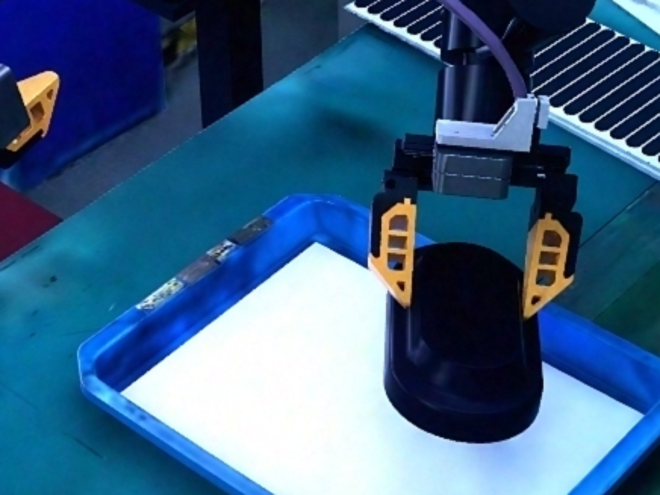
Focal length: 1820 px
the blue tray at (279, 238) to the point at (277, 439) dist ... 0.6 feet.
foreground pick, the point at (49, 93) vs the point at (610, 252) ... The point at (49, 93).
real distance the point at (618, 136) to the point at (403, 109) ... 0.5 feet.
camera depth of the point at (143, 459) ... 3.7 feet.
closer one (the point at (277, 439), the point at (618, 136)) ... The point at (277, 439).
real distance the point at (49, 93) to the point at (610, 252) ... 1.4 feet.
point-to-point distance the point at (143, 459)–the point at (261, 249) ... 0.6 feet.
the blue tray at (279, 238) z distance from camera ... 4.2 feet.
